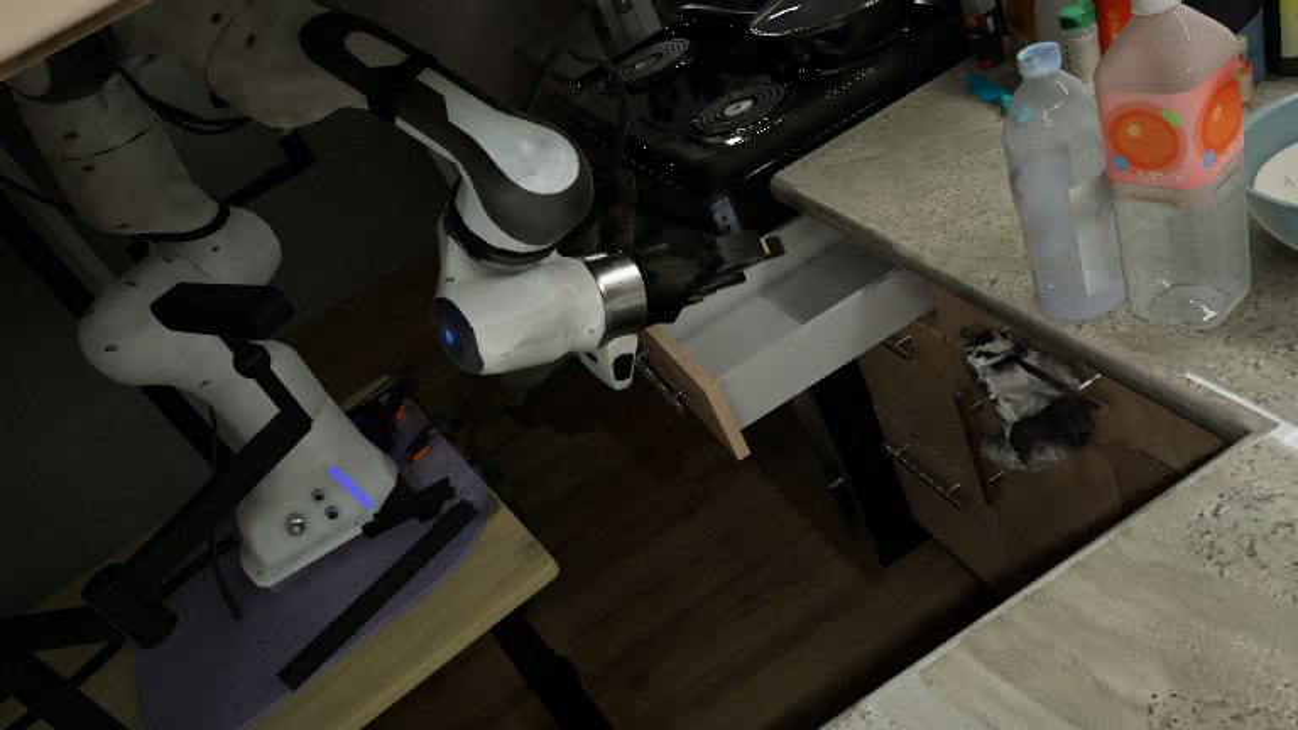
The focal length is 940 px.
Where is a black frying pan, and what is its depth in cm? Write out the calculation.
Pixel: (796, 49)
Endpoints: (767, 54), (909, 16)
Span in pixels = sqrt((909 - 767)**2 + (54 - 16)**2) = 147 px
True span ~ 22.0 cm
Depth = focal length * true span / span in pixels = 940 * 22.0 / 147 = 140.7 cm
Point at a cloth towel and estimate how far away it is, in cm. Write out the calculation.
Pixel: (1053, 428)
Endpoints: (1014, 338), (1043, 471)
Span in pixels = sqrt((1043 - 1014)**2 + (471 - 338)**2) = 136 px
True span ~ 14.6 cm
Depth = focal length * true span / span in pixels = 940 * 14.6 / 136 = 100.9 cm
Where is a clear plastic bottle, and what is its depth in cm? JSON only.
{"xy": [1178, 215], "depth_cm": 73.9}
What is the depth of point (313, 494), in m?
1.123
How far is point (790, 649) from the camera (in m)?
1.771
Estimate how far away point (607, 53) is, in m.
2.248
